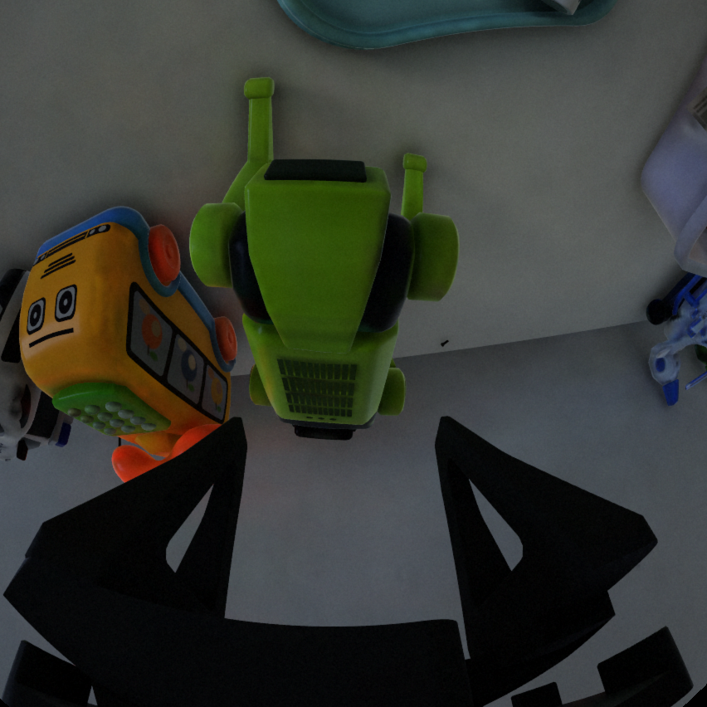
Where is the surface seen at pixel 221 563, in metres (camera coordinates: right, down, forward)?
(-0.037, 0.061, 0.083)

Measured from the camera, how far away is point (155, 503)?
55mm

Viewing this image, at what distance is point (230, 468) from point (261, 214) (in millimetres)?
79

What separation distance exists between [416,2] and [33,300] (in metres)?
0.166

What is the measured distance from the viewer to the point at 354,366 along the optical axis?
9.6 cm

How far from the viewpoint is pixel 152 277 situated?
114mm

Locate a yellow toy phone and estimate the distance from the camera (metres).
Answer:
(124,315), 0.099 metres

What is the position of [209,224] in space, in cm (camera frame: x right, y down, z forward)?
(-3.4, -3.0, 7.4)

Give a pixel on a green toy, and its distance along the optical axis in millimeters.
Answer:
(337,269), 64 millimeters

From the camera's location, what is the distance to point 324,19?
68 millimetres

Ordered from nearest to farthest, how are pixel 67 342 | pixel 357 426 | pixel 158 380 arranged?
pixel 67 342 → pixel 158 380 → pixel 357 426

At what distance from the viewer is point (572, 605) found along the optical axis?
4.9cm

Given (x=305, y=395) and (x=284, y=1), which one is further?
(x=305, y=395)

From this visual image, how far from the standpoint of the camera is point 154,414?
118 millimetres

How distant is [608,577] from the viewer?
4.3 cm

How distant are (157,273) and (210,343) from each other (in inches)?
2.23

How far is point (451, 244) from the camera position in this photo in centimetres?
7.5

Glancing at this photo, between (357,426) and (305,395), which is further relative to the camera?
(357,426)

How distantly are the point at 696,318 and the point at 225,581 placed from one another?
1.350 feet
